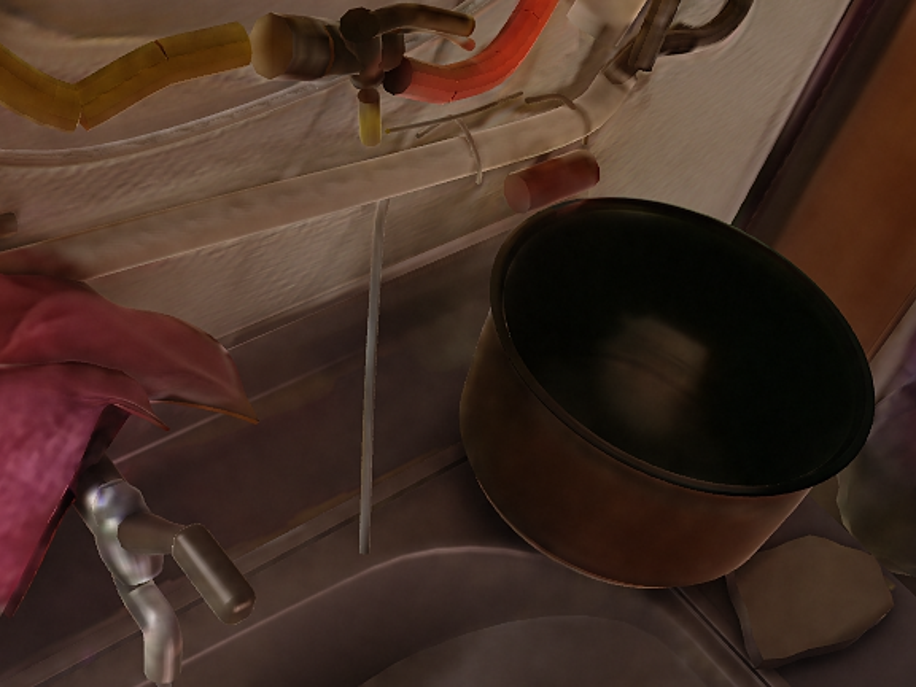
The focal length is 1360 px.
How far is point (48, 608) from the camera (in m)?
0.728
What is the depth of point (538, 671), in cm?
85.9
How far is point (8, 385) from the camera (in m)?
0.533
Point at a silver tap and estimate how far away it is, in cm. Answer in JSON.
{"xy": [116, 503], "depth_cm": 53.4}
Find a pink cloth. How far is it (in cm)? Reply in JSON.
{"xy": [16, 372], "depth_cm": 53.4}
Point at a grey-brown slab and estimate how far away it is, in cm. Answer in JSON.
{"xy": [822, 609], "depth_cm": 82.5}
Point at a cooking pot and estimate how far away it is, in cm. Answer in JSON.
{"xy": [706, 419], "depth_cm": 92.3}
